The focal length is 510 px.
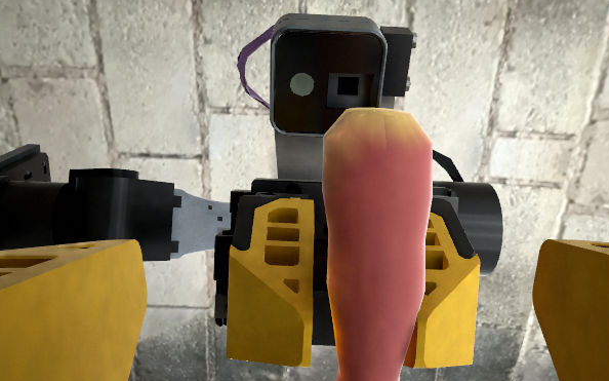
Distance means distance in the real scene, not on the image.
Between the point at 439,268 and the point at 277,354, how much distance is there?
2.27 inches

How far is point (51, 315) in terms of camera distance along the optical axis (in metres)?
0.061

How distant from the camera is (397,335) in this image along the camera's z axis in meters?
0.128

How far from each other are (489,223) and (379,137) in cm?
19.1

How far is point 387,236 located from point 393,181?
0.044 ft

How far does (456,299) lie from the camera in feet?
0.470

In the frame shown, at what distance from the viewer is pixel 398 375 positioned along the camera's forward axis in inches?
5.39

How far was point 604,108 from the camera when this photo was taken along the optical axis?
1062 mm

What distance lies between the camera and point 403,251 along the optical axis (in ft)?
0.396

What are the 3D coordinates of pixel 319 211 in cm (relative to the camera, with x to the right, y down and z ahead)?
(0.6, 0.8, 20.5)

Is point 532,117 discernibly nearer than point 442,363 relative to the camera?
No

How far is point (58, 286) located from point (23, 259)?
0.014 meters

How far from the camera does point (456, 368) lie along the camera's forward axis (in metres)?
1.358

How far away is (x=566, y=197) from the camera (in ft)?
3.769

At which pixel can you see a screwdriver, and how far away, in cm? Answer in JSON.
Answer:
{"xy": [380, 208], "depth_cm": 11.6}

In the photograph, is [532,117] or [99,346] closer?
[99,346]

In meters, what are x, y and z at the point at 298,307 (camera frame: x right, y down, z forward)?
(-0.001, 0.030, 0.132)
